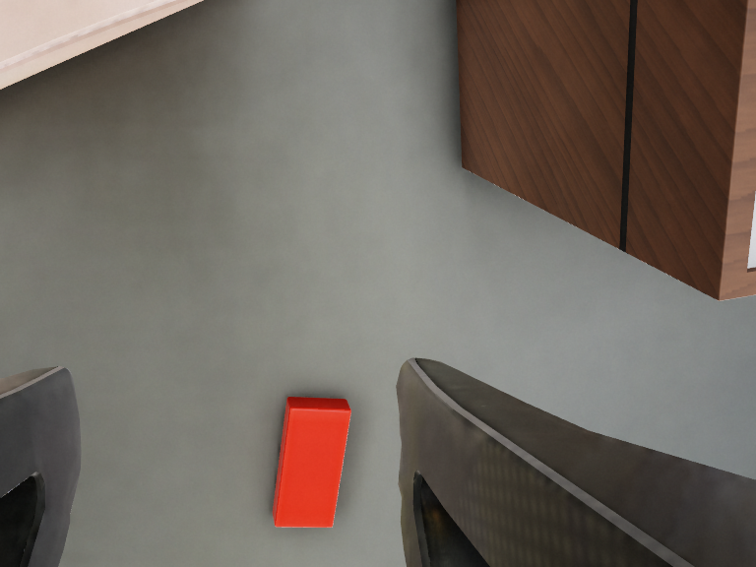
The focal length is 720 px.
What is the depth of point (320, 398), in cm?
22.3
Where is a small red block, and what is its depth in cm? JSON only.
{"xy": [313, 451], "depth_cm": 22.1}
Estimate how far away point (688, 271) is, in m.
0.111
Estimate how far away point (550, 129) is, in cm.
14.8
